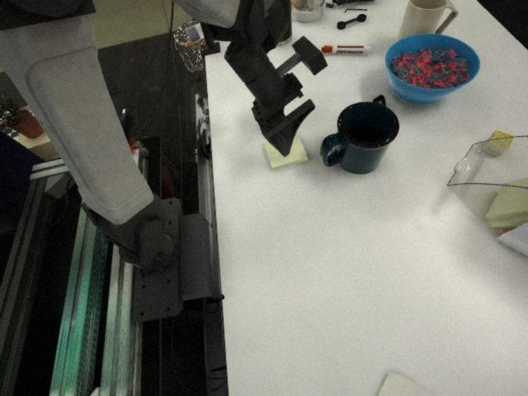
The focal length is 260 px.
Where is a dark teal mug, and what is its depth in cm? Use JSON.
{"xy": [352, 154], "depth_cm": 47.1}
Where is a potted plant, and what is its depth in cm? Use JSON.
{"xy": [16, 118], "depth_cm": 61.4}
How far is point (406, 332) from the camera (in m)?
0.389
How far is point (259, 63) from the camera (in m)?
0.413
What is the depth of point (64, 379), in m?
0.379
